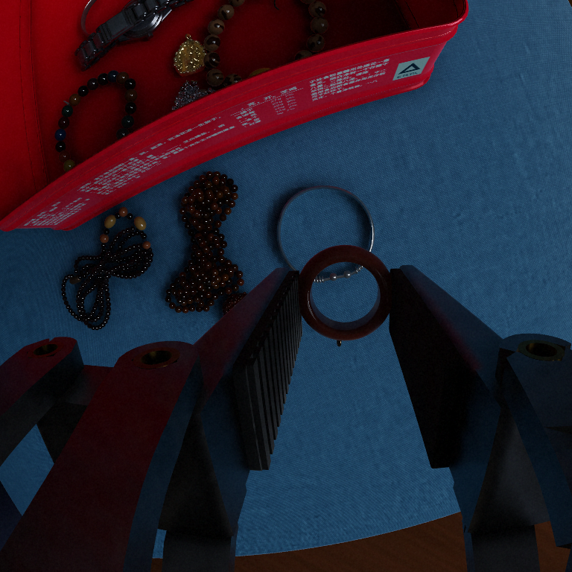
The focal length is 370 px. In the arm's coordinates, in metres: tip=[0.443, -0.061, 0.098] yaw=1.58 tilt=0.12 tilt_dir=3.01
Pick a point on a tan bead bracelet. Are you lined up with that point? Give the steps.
Tan bead bracelet: at (211, 76)
Going straight down, the gripper lands at: (341, 272)
Offset right in the image ≈ -0.066 m
Offset up in the image ≈ 0.110 m
Image right, in the arm's axes = (cos(yaw), sin(yaw)) = (cos(1.58), sin(1.58)) = (-0.009, 1.000)
Image up, in the arm's axes = (-sin(yaw), cos(yaw)) = (-1.000, -0.009)
Move = offset right × image right + offset up × image up = -0.066 × (-0.009, 1.000) + 0.110 × (-1.000, -0.009) = (-0.109, -0.067) m
Target = tip + move = (0.443, -0.061) + (-0.109, -0.067) = (0.334, -0.128) m
Distance to move = √((-0.109)² + (-0.067)²) = 0.128 m
Lined up (within 0.02 m)? 0.128 ≥ 0.02, so no
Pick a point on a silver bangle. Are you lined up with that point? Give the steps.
Silver bangle: at (278, 232)
Going straight down, the gripper lands at: (341, 272)
Offset right in the image ≈ -0.032 m
Offset up in the image ≈ 0.022 m
Image right, in the arm's axes = (cos(yaw), sin(yaw)) = (cos(1.58), sin(1.58)) = (-0.009, 1.000)
Image up, in the arm's axes = (-sin(yaw), cos(yaw)) = (-1.000, -0.009)
Move = offset right × image right + offset up × image up = -0.032 × (-0.009, 1.000) + 0.022 × (-1.000, -0.009) = (-0.022, -0.032) m
Target = tip + move = (0.443, -0.061) + (-0.022, -0.032) = (0.421, -0.093) m
Distance to move = √((-0.022)² + (-0.032)²) = 0.039 m
Lined up (within 0.02 m)? 0.039 ≥ 0.02, so no
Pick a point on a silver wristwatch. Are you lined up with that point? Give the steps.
Silver wristwatch: at (129, 21)
Going straight down, the gripper lands at: (341, 272)
Offset right in the image ≈ -0.122 m
Offset up in the image ≈ 0.158 m
Image right, in the arm's axes = (cos(yaw), sin(yaw)) = (cos(1.58), sin(1.58)) = (-0.009, 1.000)
Image up, in the arm's axes = (-sin(yaw), cos(yaw)) = (-1.000, -0.009)
Move = offset right × image right + offset up × image up = -0.122 × (-0.009, 1.000) + 0.158 × (-1.000, -0.009) = (-0.157, -0.123) m
Target = tip + move = (0.443, -0.061) + (-0.157, -0.123) = (0.286, -0.184) m
Distance to move = √((-0.157)² + (-0.123)²) = 0.199 m
Lined up (within 0.02 m)? 0.199 ≥ 0.02, so no
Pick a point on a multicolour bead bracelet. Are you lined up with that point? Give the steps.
Multicolour bead bracelet: at (94, 83)
Going straight down, the gripper lands at: (341, 272)
Offset right in the image ≈ -0.148 m
Offset up in the image ≈ 0.124 m
Image right, in the arm's axes = (cos(yaw), sin(yaw)) = (cos(1.58), sin(1.58)) = (-0.009, 1.000)
Image up, in the arm's axes = (-sin(yaw), cos(yaw)) = (-1.000, -0.009)
Move = offset right × image right + offset up × image up = -0.148 × (-0.009, 1.000) + 0.124 × (-1.000, -0.009) = (-0.123, -0.149) m
Target = tip + move = (0.443, -0.061) + (-0.123, -0.149) = (0.320, -0.210) m
Distance to move = √((-0.123)² + (-0.149)²) = 0.193 m
Lined up (within 0.02 m)? 0.193 ≥ 0.02, so no
